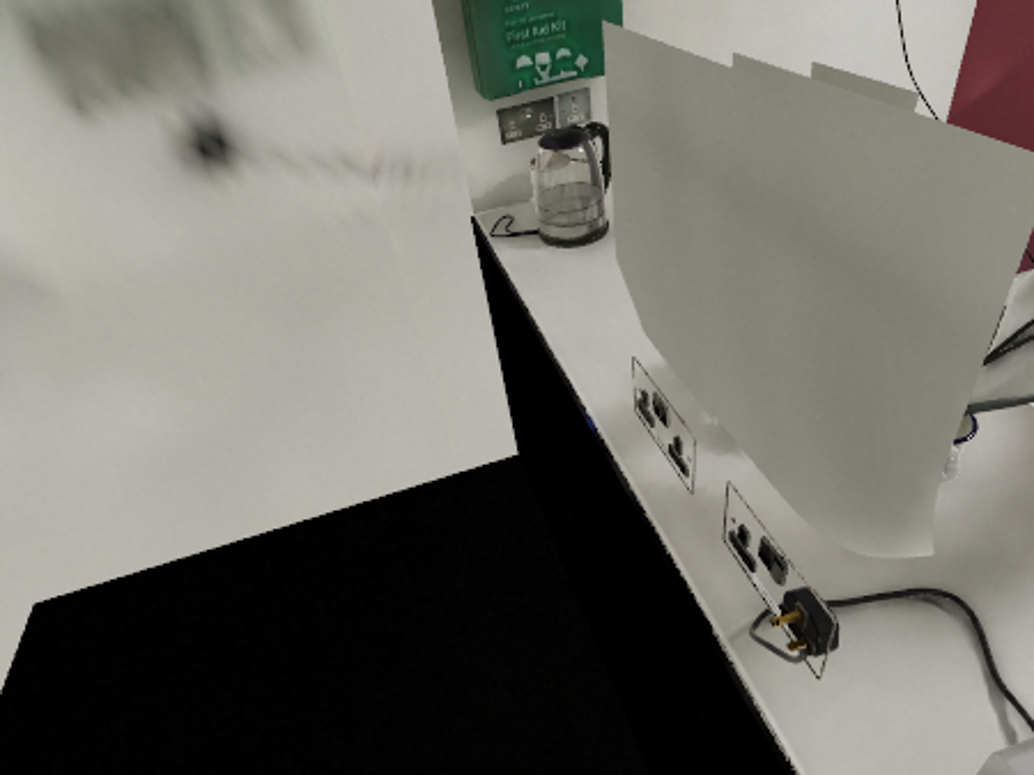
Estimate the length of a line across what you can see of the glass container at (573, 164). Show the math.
Real size ≈ 24.0 cm
Edge pixels: (573, 124), (573, 236)
Size in the image = 236 − 124 = 112 px
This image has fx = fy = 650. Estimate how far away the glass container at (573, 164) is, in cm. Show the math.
Distance = focal length × real size / size in the image = 650 × 24.0 / 112 = 139.3 cm
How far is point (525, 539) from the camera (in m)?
1.953
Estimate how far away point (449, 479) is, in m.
2.193
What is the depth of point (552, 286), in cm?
136.3
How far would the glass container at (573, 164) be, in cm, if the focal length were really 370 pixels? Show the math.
Distance = focal length × real size / size in the image = 370 × 24.0 / 112 = 79.3 cm
